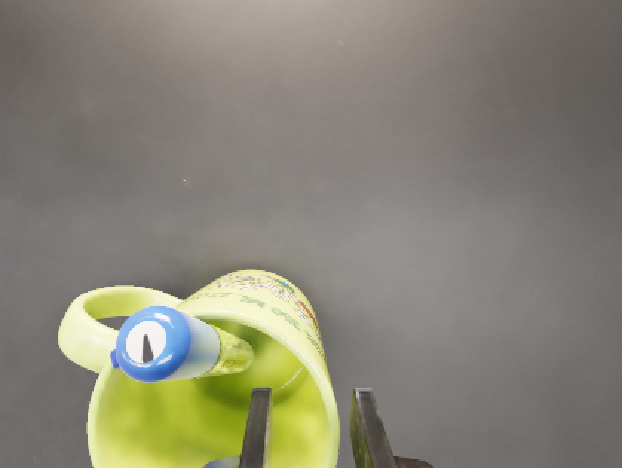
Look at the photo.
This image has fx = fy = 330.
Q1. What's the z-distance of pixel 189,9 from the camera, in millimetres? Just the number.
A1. 195

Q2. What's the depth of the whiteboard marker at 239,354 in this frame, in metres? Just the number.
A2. 0.141

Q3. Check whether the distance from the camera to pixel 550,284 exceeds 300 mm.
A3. no

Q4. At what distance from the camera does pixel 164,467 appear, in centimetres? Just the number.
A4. 13.0

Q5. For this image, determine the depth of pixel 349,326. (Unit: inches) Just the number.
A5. 8.2

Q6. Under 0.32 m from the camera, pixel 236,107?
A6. yes

